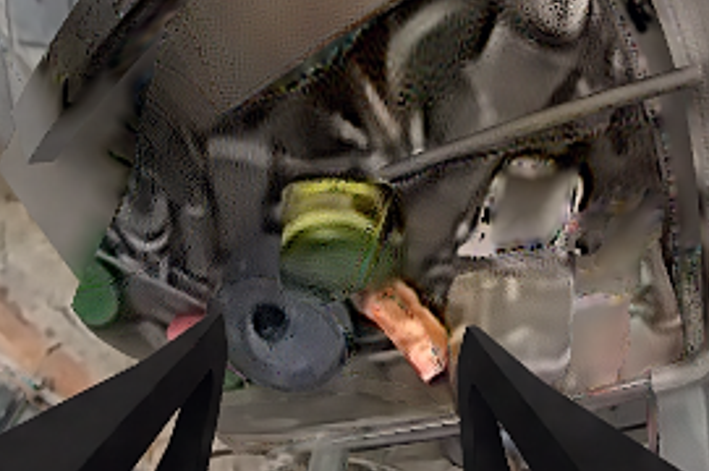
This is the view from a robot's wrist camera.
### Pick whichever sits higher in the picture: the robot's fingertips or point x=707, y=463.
the robot's fingertips

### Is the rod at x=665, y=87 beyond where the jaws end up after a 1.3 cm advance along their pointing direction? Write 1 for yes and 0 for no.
1

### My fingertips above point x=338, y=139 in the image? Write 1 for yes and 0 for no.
0

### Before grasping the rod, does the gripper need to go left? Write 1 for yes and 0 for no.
0

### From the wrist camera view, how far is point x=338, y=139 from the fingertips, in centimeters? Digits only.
10.4

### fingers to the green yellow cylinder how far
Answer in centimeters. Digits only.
5.5

